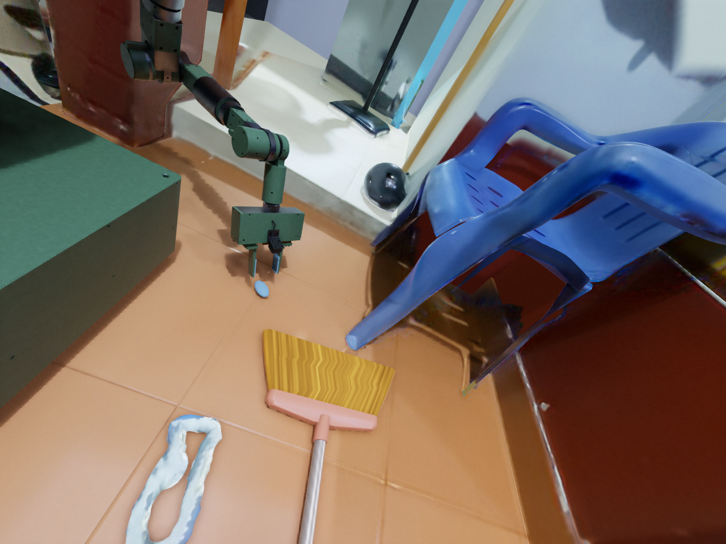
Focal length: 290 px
<question>I'm checking: the broom at <298, 372> further than 20 inches from the camera? (Y/N)</question>
<answer>Y</answer>
<question>How far does the glossy black sphere at <391, 182> lie from the point of view of this shot? Tell me briefly.</question>
<answer>Roughly 42.1 inches from the viewpoint.</answer>
<question>Which object has the greater depth, the blue plastic chair at <636, 169> or pixel <524, 226>? Tell me briefly.</question>
<answer>Pixel <524, 226> is farther.</answer>
